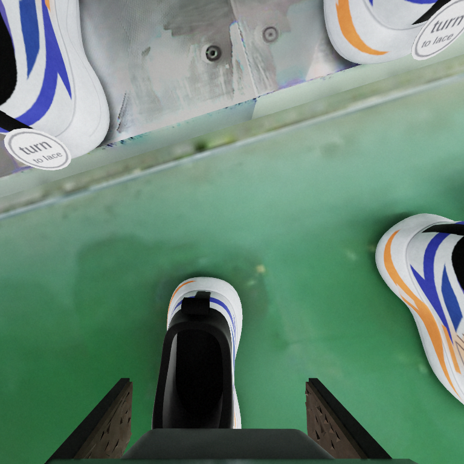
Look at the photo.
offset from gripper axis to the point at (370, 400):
right 7.6 inches; down 4.3 inches
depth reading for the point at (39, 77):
5.6 inches
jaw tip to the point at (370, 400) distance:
11.4 inches
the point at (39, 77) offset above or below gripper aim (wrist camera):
up 7.4 inches
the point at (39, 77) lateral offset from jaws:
left 4.7 inches
